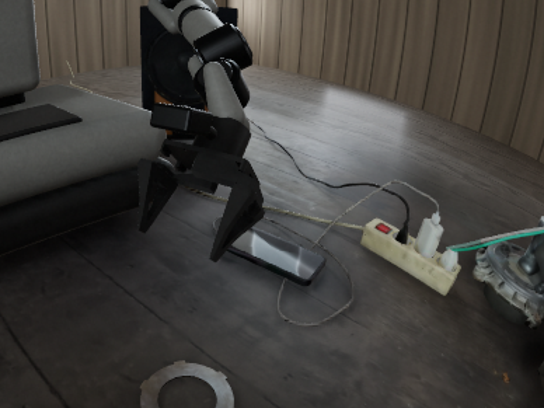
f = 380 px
Input: Estimate, in the real 3D scene, the distance from the grey engine case @ 506,275 to the black phone @ 250,248.
1) 293 cm 2) 80 cm 3) 42 cm 4) 154 cm
Output: 3)
Input: Camera distance of the black phone @ 250,248?
1) 57 cm 2) 28 cm
Output: 1)
Input: How much further from the lens than the spot at pixel 9,311 is the grey engine case @ 506,275?
1) 14 cm 2) 10 cm
Output: 1)
